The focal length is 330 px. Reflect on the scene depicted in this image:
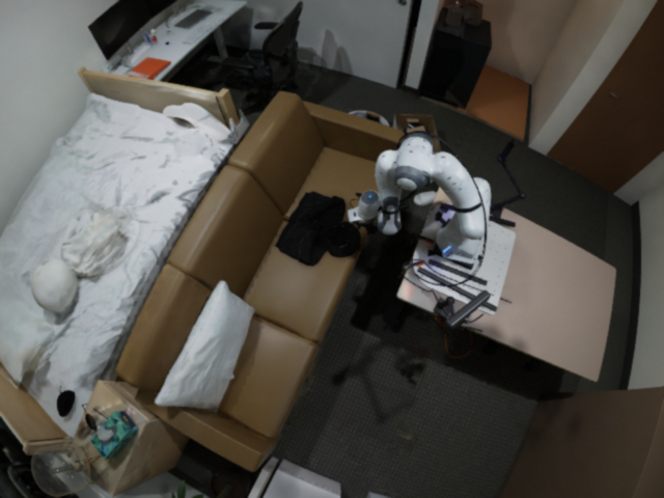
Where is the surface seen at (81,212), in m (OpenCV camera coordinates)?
(-1.629, -0.240, 1.735)

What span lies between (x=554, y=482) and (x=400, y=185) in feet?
6.05

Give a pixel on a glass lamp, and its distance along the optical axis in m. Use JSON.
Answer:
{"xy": [56, 462], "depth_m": 0.853}

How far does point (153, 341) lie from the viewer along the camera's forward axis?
1.30 meters

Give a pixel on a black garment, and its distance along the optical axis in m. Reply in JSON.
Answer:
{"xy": [313, 212], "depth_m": 1.916}

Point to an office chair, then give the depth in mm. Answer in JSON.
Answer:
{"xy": [270, 62], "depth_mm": 2121}

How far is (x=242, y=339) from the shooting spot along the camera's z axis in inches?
61.14

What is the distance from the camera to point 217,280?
157.1cm

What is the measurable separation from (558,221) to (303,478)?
2.77 meters

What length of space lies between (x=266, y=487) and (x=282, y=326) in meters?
1.14

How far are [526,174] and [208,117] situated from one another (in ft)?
8.58

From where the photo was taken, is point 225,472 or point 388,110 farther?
point 388,110

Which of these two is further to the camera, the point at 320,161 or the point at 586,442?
the point at 320,161

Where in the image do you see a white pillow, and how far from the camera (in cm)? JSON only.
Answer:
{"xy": [229, 322], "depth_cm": 144.5}

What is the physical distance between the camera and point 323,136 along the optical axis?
2080mm

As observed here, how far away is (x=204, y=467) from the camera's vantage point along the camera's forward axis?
179.3 cm

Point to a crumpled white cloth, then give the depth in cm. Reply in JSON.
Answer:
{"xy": [103, 241], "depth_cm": 160.8}

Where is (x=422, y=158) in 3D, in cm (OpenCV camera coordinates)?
(29.0, -29.0, 101.2)

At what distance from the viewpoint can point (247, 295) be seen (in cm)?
181.2

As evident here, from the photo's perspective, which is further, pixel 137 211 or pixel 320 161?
pixel 320 161

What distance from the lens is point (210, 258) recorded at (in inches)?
59.16

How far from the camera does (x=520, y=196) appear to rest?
1.43 m
